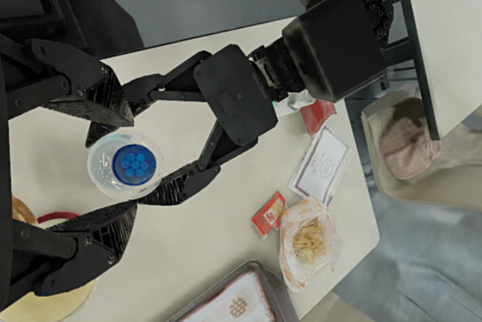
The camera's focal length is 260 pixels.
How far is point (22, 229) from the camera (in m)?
0.089
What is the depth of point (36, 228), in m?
0.094
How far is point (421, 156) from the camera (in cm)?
112.0
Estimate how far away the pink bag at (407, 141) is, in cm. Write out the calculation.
Physical size ≈ 31.9 cm
Opposite edges: (392, 105), (420, 172)
Size in pixels = sqrt((420 - 392)^2 + (172 - 105)^2) = 73 px
Distance from the camera = focal length * physical size / size in pixels = 260 * 31.9 / 73 = 113.6 cm
